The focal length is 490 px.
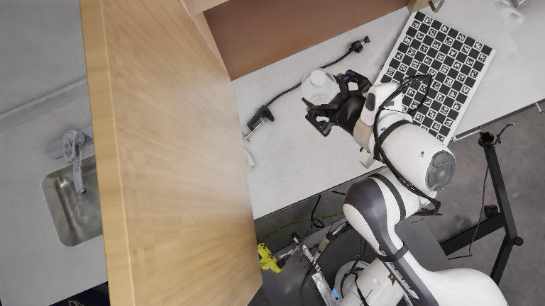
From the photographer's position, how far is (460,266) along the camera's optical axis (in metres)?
2.366

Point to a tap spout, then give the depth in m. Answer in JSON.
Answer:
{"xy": [77, 154], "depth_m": 1.601}

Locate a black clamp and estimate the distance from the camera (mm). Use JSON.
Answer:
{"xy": [264, 111], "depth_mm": 1628}

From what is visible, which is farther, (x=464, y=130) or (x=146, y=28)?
(x=464, y=130)

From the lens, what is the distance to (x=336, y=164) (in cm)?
161.2

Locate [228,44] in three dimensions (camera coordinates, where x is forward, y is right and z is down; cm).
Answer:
(115.3, -10.4, -25.5)

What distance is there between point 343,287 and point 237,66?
2.244ft

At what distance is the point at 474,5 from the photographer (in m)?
1.632

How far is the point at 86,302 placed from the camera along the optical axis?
2.274 meters

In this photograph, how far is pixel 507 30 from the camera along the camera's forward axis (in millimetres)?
1613

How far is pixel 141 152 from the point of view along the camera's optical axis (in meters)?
0.429

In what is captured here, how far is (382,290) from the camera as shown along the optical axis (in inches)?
46.27

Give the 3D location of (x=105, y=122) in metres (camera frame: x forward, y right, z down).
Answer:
(0.380, -0.129, -0.023)

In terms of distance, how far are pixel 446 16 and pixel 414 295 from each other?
1.095 m

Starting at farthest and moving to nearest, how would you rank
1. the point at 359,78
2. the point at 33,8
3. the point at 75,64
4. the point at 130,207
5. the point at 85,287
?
the point at 85,287 > the point at 75,64 > the point at 33,8 > the point at 359,78 > the point at 130,207

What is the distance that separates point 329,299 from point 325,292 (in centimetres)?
2.8

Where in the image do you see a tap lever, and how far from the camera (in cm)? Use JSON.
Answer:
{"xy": [69, 137], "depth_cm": 158.9}

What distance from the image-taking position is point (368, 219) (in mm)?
834

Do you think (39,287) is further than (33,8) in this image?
Yes

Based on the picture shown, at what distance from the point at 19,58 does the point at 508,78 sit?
147.1 centimetres
